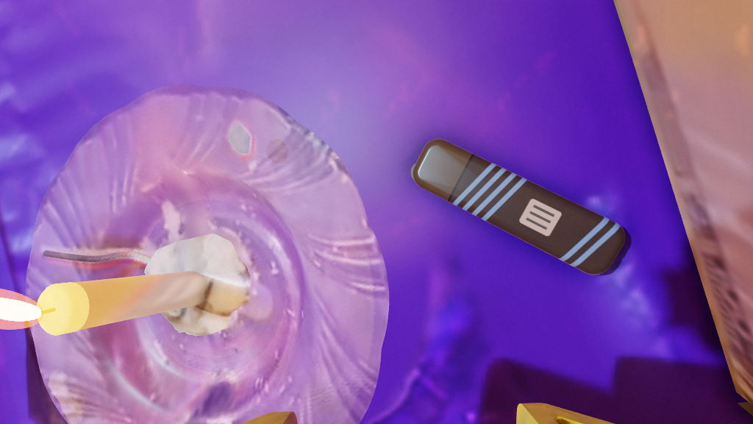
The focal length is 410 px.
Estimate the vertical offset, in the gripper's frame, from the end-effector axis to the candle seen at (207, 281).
down by 2.0 cm

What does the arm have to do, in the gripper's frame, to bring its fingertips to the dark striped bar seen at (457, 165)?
right by 2.3 cm, then up by 3.8 cm, then forward by 9.0 cm

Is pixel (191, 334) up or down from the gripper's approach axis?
down

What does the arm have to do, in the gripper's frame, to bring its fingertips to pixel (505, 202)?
right by 4.0 cm, then up by 2.6 cm, then forward by 8.2 cm

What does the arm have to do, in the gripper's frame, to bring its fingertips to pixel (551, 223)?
right by 5.6 cm, then up by 2.0 cm, then forward by 7.6 cm

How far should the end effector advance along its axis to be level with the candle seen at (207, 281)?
10.1 cm

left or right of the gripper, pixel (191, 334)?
left

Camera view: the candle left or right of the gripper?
left

